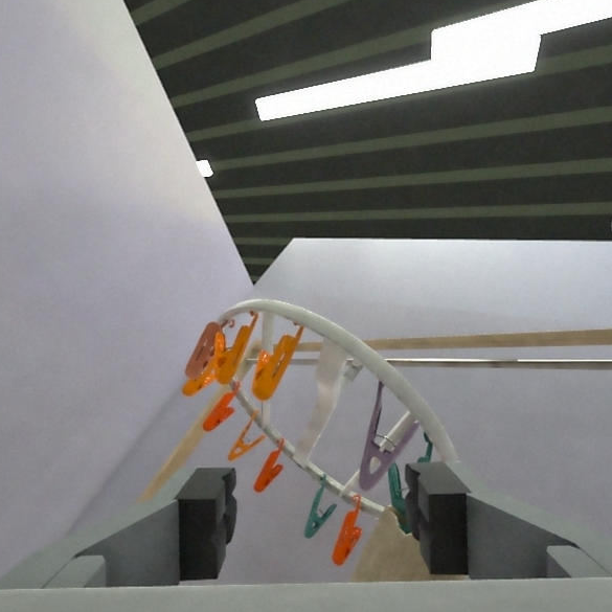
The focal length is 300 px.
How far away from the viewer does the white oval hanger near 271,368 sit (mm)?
225 mm
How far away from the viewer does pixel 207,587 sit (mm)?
35 mm
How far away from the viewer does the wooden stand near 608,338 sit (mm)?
280 mm
